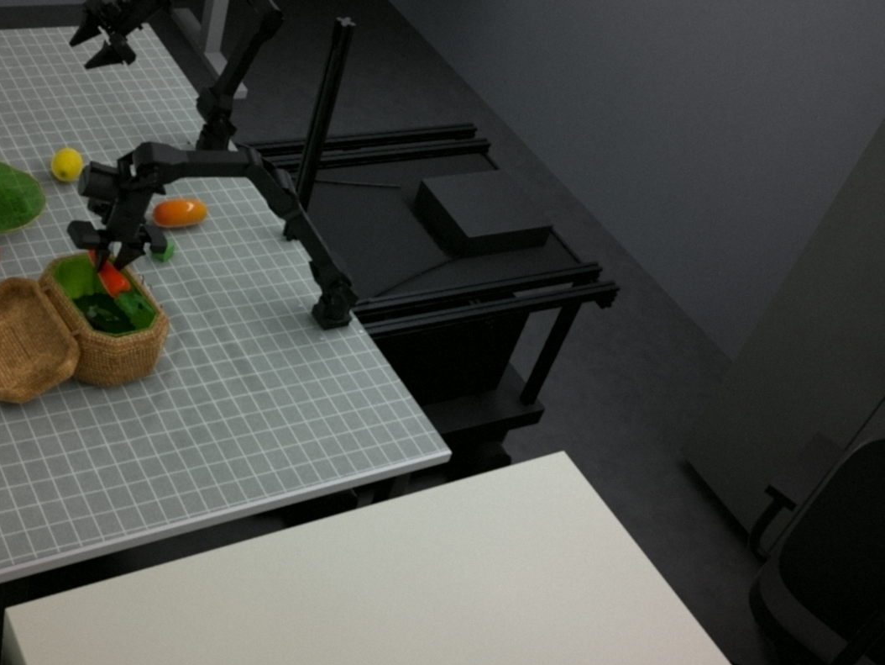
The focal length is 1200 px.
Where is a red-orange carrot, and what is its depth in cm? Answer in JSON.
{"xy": [117, 285], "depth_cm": 222.6}
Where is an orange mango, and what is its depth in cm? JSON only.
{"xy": [194, 211], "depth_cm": 261.3}
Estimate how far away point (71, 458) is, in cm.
210.1
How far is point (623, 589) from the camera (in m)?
2.182
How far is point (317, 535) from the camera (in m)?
2.109
